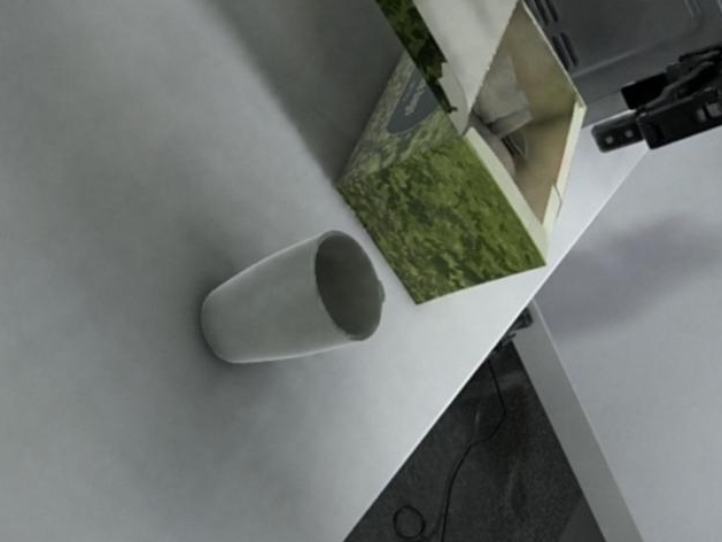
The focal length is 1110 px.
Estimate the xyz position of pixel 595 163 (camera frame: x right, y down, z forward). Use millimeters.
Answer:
(290, -133, 1375)

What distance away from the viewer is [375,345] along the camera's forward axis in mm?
873

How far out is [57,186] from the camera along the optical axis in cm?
64.9

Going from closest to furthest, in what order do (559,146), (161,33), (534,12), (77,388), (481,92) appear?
(77,388)
(161,33)
(481,92)
(559,146)
(534,12)

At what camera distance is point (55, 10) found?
27.05 inches

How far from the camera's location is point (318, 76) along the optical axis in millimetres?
915

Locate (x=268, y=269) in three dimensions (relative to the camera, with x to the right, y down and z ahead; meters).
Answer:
(-0.057, -0.001, 0.681)

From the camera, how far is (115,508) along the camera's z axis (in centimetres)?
62.0

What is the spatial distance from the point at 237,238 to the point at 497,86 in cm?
30.2

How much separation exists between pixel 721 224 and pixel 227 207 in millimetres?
2142

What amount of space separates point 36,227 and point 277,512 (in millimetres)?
244

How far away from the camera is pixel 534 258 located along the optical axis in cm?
87.3

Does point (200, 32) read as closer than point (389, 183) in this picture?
Yes

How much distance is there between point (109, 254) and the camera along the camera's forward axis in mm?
668

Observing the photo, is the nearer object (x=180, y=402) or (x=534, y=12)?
(x=180, y=402)

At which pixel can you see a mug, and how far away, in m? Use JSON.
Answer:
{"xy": [274, 319], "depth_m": 0.672}

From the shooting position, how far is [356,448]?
81.5 cm

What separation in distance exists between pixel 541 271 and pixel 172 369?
56.5 cm
